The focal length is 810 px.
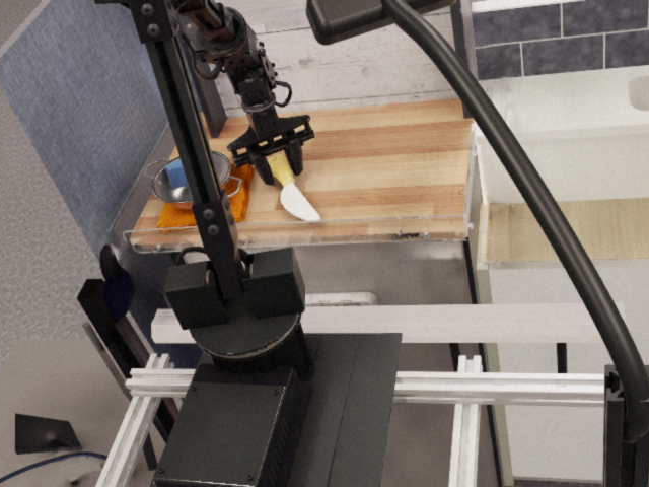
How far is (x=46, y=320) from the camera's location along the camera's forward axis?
5.910ft

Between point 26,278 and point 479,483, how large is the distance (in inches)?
48.02

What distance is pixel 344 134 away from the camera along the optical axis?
1.012m

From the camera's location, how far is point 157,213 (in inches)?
38.42

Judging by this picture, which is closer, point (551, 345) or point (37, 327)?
point (551, 345)

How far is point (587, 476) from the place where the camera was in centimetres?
120.9

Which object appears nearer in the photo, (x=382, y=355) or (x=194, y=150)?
(x=194, y=150)

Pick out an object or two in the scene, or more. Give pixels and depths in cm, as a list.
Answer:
- toy knife (295, 206): 90.5 cm

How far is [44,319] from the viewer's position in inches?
71.08

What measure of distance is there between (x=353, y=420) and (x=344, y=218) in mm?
272

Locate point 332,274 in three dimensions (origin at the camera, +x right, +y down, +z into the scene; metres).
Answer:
(0.009, 0.036, 0.947)

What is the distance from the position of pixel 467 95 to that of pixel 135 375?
515 mm

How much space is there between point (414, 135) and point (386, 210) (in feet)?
0.451

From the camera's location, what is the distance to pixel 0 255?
2.022 meters

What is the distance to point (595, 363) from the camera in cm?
103.0

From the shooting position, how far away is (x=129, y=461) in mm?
744

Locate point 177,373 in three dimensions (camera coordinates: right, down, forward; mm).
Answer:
(-141, 125, 774)

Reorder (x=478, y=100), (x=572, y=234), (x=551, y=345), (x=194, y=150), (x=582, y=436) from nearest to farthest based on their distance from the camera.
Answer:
1. (x=572, y=234)
2. (x=478, y=100)
3. (x=194, y=150)
4. (x=551, y=345)
5. (x=582, y=436)
